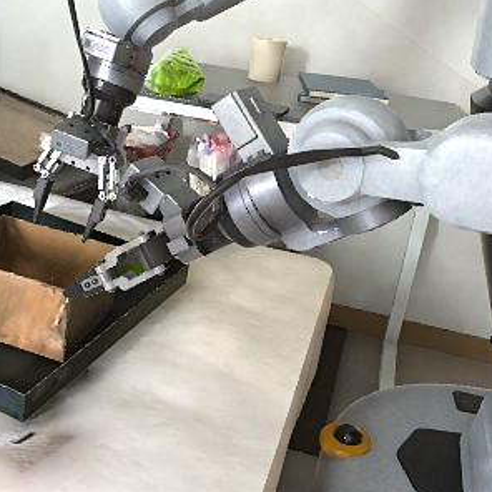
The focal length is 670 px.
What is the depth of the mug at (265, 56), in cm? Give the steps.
Actual size ≈ 8.9 cm
Endpoints: (262, 81), (269, 38)
Size in pixels = sqrt((269 - 262)^2 + (81 - 38)^2) = 44 px
Depth = focal length * actual size / size in pixels = 670 * 8.9 / 44 = 135.5 cm
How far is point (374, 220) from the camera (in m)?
0.505
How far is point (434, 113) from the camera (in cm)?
132.7
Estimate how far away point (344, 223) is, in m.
0.522
